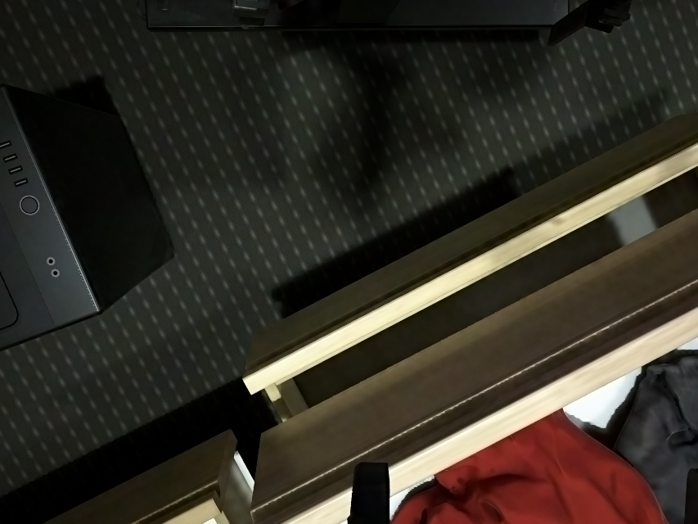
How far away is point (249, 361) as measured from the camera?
2.570ft

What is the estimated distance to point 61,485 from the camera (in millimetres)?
1223

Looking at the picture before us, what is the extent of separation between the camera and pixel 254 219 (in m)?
1.191

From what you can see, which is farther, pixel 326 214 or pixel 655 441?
pixel 326 214

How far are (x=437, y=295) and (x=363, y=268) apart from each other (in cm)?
49.2

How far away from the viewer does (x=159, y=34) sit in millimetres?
1143

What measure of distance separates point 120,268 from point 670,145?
2.048 feet

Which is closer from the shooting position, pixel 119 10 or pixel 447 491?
pixel 447 491

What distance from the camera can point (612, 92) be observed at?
47.58 inches

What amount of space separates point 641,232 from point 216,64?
0.682 metres

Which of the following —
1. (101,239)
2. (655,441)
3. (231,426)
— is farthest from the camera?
(231,426)

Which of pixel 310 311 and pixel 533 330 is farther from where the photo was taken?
pixel 310 311

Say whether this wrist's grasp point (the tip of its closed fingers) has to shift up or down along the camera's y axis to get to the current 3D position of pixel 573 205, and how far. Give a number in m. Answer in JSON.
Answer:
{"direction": "up", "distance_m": 0.110}

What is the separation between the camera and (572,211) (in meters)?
0.727

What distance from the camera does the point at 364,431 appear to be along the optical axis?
56.5 centimetres

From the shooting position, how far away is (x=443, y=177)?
1205 millimetres

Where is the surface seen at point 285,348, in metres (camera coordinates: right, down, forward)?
(-0.067, 0.090, 0.768)

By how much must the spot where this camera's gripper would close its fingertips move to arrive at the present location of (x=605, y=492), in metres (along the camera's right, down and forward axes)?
(0.166, 0.133, 0.424)

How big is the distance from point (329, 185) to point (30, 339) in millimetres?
580

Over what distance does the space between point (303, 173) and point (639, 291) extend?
71.2cm

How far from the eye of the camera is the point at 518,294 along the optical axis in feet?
3.006

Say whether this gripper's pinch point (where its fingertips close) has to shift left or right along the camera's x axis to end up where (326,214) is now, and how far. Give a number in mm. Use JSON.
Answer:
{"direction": "left", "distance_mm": 77}

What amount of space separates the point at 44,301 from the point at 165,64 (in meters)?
0.551

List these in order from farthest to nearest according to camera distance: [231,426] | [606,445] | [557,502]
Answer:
[231,426] > [606,445] > [557,502]

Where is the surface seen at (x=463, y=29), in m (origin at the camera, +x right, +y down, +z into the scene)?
(0.175, -0.356, 1.116)

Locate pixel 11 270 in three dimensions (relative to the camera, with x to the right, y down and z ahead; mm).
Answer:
(-325, 8, 715)

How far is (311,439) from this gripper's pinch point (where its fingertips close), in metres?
0.460
